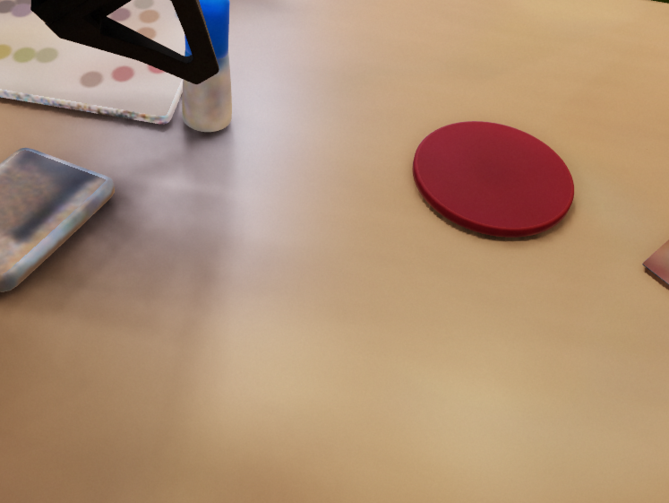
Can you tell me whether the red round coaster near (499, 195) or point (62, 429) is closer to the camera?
point (62, 429)
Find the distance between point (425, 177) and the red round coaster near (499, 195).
40 mm
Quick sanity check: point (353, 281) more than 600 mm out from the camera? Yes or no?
no
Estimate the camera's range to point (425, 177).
448 mm
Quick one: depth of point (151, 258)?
395 mm
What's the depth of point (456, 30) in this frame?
563 mm
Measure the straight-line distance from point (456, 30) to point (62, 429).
375 mm
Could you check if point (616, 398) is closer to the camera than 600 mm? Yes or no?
yes
